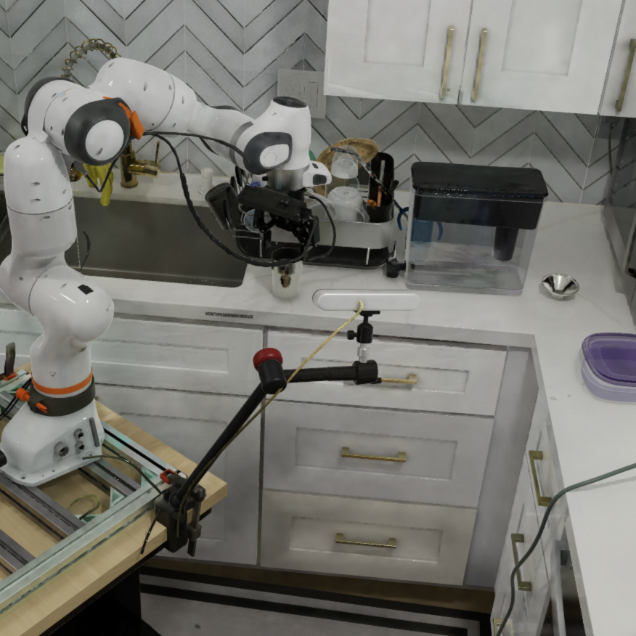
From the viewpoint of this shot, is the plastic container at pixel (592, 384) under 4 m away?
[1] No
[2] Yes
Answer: 2
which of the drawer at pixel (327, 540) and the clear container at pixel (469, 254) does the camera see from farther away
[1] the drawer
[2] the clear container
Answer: 1
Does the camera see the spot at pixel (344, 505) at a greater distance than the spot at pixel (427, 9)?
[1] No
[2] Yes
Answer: 2
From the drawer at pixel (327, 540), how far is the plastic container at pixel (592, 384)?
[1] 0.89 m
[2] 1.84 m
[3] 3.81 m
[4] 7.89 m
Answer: 1
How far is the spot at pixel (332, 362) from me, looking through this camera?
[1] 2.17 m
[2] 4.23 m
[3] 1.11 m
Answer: 1
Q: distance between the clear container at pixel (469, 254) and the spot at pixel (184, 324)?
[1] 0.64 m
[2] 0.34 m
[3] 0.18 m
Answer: 1
